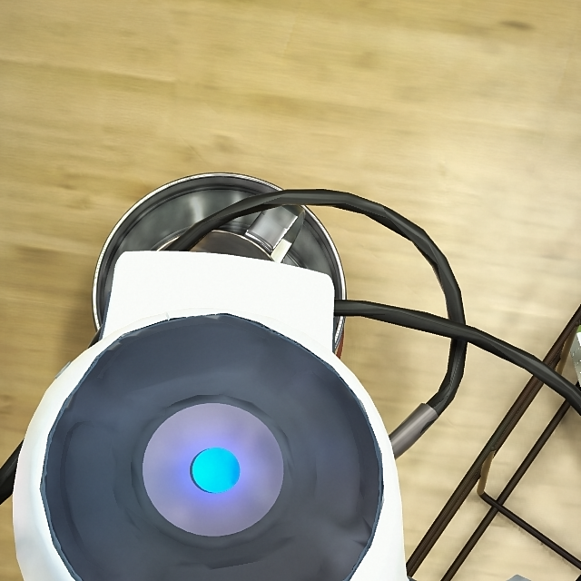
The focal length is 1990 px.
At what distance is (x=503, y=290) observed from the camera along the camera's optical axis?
980 millimetres

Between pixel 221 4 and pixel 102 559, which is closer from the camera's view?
pixel 102 559

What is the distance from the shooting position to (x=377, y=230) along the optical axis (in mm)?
986

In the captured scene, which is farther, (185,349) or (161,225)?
(161,225)

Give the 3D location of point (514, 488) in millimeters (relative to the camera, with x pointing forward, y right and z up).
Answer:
(959, 108, -96)

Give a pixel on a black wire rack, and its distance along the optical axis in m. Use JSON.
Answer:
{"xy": [514, 414], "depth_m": 0.854}

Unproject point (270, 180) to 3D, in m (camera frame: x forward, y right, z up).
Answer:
(0.991, -0.010, 0.055)

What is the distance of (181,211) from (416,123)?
0.14 m

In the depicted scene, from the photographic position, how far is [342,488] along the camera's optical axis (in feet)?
1.30

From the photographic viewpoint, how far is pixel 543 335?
3.201ft

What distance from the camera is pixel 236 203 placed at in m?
0.60

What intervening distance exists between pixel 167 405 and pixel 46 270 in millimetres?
585

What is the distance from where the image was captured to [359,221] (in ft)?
3.24

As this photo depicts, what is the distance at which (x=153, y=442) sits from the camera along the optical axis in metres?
0.40

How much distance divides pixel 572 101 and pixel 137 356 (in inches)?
24.77

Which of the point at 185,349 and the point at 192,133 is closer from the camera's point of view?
the point at 185,349

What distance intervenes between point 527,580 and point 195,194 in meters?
0.38

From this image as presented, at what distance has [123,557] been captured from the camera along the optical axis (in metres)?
0.39
